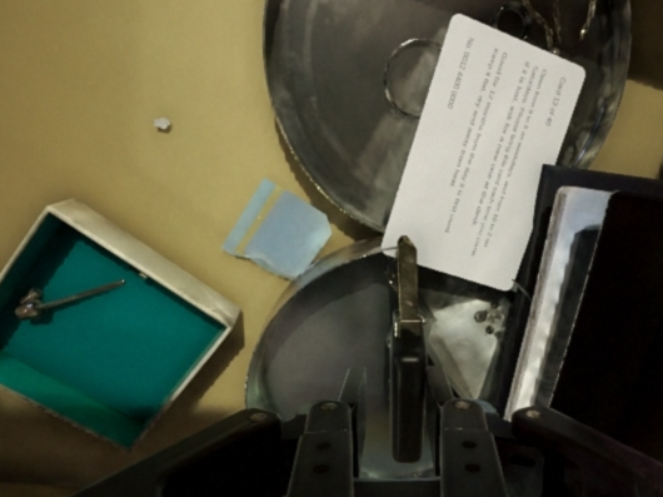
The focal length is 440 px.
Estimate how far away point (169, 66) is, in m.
0.15
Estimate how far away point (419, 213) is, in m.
0.16
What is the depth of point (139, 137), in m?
0.16
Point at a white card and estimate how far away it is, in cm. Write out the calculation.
Location: (499, 145)
Opposite edges: (443, 271), (520, 40)
Apparent span = √((520 - 443)² + (271 - 40)²) = 243 px
Physical span ≈ 8.6 cm
Distance from the camera = focal length × physical span / apparent span = 440 × 8.6 / 243 = 15.6 cm
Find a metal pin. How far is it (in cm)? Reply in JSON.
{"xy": [23, 313], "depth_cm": 16.2}
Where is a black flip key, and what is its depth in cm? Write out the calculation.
Location: (412, 383)
Opposite edges: (390, 349), (426, 348)
Apparent span = √((426 - 390)² + (349 - 348)²) = 36 px
Physical span ≈ 1.4 cm
Distance from the camera = focal length × physical span / apparent span = 440 × 1.4 / 36 = 17.1 cm
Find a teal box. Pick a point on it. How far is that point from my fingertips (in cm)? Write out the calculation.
Where the fingertips would meet: at (395, 391), depth ≈ 16.9 cm
Teal box: at (84, 364), depth ≈ 17.9 cm
Forward = object depth - fingertip depth = 17.9 - 16.9 = 1.0 cm
Right of the fingertips ≈ -12.7 cm
Down from the fingertips ≈ -0.8 cm
Total distance = √(forward² + right² + down²) = √(1.0² + (-12.7)² + (-0.8)²) = 12.8 cm
